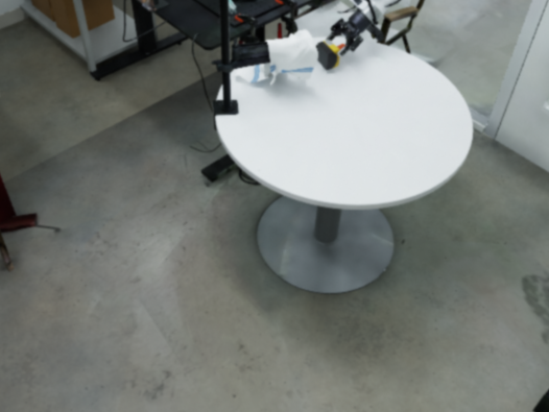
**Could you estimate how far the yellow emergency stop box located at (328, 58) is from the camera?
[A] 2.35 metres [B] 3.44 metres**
A

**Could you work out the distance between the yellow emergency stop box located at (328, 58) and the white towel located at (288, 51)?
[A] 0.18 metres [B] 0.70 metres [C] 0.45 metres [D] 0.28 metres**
D

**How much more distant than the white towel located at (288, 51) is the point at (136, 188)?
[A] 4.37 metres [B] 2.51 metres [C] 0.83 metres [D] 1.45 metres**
C

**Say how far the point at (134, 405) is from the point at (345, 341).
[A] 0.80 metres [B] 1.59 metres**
A

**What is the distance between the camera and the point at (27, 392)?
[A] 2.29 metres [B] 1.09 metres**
A

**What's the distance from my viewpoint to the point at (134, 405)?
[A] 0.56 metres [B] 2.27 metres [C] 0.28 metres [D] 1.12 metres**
B

